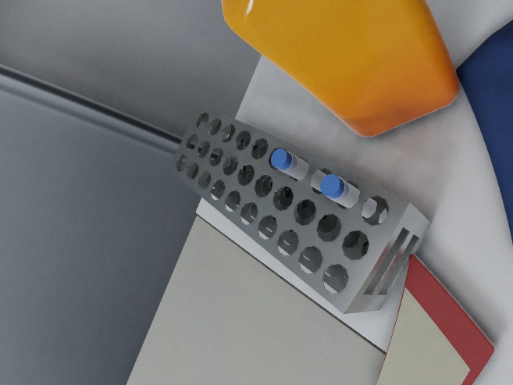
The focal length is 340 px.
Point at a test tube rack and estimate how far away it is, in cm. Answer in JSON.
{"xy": [364, 273], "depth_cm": 20.8}
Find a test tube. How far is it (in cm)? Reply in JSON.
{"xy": [300, 167], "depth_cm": 25.6}
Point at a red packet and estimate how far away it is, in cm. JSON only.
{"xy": [419, 341], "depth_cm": 21.5}
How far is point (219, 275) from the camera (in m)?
0.421
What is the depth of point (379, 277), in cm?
23.1
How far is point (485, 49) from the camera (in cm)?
20.5
